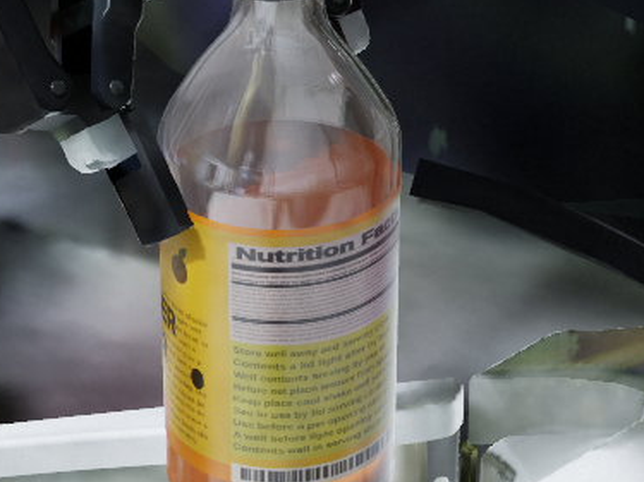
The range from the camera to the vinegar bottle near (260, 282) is 31.5 inches.
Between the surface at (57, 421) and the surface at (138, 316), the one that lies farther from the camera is the surface at (138, 316).
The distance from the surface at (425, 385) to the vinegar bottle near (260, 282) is 14.9 inches.
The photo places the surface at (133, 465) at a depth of 42.5 inches.
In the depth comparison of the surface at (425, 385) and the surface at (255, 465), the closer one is the surface at (255, 465).
